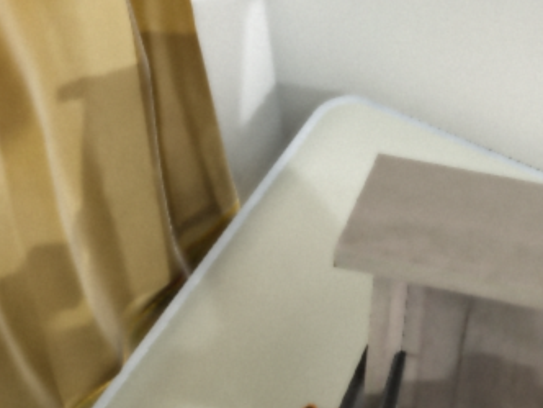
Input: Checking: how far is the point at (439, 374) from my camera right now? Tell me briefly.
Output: The scene depth at the point at (439, 374) is 76cm.
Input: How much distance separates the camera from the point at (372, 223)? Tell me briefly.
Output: From the lens, the point at (372, 223) is about 64cm away.
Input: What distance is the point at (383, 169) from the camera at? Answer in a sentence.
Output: From the viewpoint of this photo, the point at (383, 169) is 69cm away.
